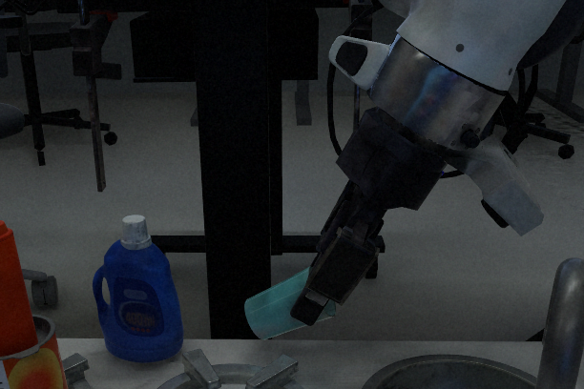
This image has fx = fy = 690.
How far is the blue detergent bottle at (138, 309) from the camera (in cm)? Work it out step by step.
Physical size ≈ 10.2 cm
Opposite edges: (126, 248), (149, 362)
Size in the image = √((149 − 126)² + (362 − 248)²) = 116 px
Distance from the camera = focal length × physical size / size in the image = 690 × 10.2 / 116 = 60.7 cm
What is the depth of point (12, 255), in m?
0.47
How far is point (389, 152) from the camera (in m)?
0.49
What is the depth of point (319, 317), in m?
0.57
